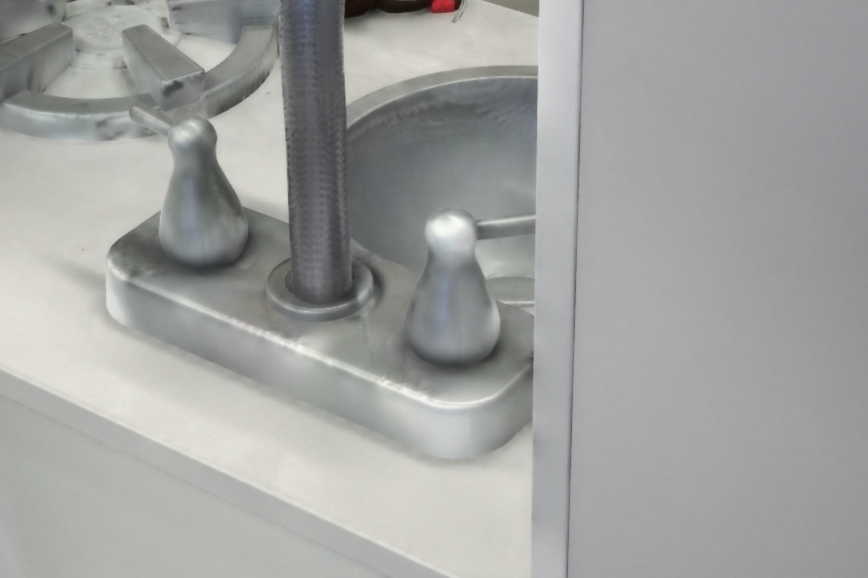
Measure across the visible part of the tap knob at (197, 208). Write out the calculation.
Real size ≈ 5.1 cm
Edges: (176, 120), (212, 268)
Size in the image = √((212 - 176)² + (268 - 120)²) = 152 px
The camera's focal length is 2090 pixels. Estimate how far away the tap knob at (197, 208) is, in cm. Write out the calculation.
Distance from the camera = focal length · real size / size in the image = 2090 · 5.1 / 152 = 70.1 cm
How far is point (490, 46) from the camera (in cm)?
85.3
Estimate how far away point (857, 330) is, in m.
0.47
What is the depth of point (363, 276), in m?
0.68
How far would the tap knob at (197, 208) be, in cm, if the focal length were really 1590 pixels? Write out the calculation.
Distance from the camera = focal length · real size / size in the image = 1590 · 5.1 / 152 = 53.3 cm
